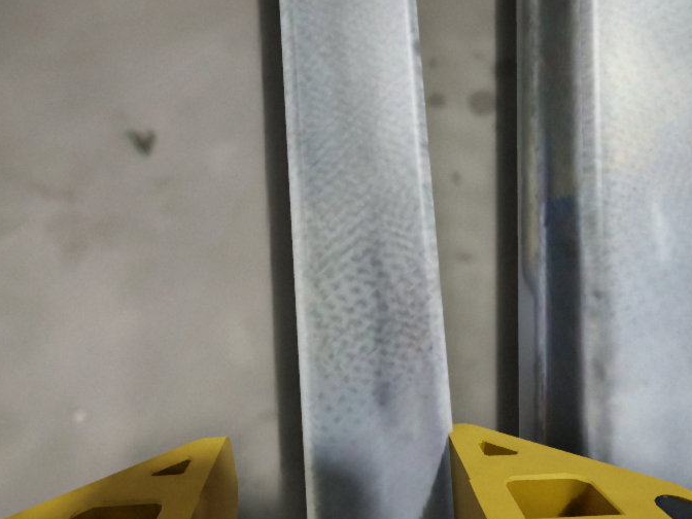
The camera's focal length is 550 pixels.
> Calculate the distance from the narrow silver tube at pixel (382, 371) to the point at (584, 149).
4.8 cm
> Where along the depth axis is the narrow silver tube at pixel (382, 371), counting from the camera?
8.7 cm
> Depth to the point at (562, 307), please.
9.2 cm
